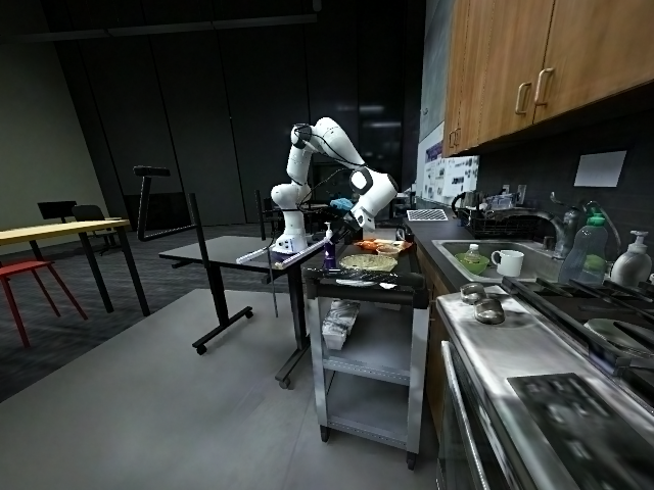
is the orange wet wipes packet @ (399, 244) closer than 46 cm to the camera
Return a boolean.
False
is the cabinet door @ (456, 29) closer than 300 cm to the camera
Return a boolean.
True
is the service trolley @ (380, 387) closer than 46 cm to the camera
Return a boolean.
False
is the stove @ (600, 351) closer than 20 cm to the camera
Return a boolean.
False
